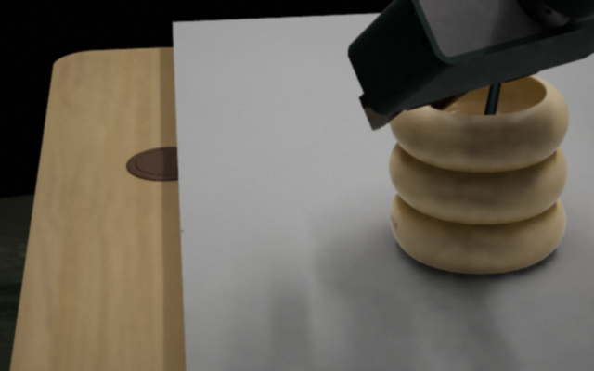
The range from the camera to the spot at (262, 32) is 4.6 ft.
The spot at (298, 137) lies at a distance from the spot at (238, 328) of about 0.9 ft.
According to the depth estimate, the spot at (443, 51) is 2.7 ft from the camera.
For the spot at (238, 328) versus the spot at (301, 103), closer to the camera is the spot at (238, 328).
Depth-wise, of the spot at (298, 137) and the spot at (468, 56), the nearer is the spot at (468, 56).
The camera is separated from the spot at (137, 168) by 4.0 ft.
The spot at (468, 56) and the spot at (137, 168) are 1.4 ft apart.
